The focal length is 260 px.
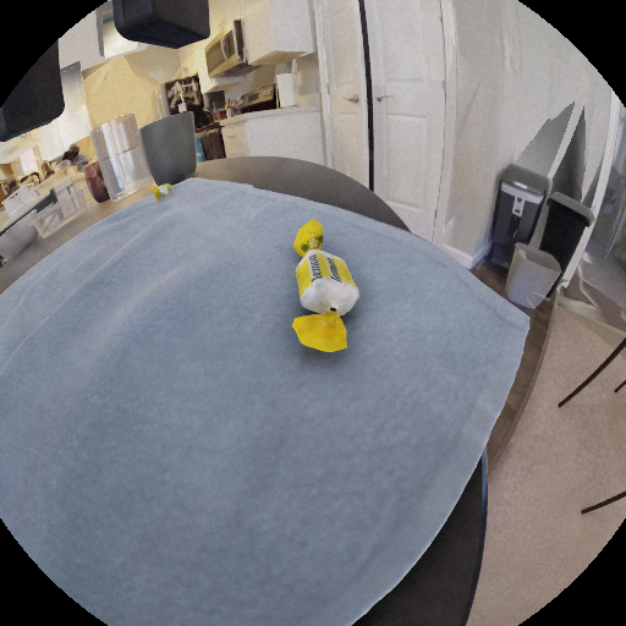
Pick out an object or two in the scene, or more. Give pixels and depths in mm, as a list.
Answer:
- waste basket [531, 286]: 952 mm
- tall bin [512, 223]: 1060 mm
- black bin [563, 239]: 858 mm
- gray mug [163, 144]: 265 mm
- sweet [339, 287]: 71 mm
- clear plastic container [60, 212]: 324 mm

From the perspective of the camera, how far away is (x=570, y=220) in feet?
2.54

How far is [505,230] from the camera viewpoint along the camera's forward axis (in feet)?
3.68

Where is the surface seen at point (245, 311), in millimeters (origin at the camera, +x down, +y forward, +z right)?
(-1, 74, -20)

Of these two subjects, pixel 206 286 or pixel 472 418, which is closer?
pixel 472 418

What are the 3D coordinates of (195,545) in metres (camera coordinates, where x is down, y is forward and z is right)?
(0.044, 0.031, -0.022)

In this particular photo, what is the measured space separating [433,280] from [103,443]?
11.1 cm

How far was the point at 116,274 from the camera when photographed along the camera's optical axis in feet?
0.38

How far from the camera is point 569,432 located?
575 millimetres

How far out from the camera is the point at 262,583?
0.086 ft

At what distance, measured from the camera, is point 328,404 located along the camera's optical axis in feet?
0.18

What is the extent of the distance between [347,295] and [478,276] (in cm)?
158.5

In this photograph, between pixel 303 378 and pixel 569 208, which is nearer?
pixel 303 378

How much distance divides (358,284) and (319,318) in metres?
0.03

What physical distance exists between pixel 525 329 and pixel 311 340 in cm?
7.4

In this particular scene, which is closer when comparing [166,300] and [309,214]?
[166,300]

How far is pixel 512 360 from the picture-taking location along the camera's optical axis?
0.06m

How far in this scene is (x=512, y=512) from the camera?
454 mm
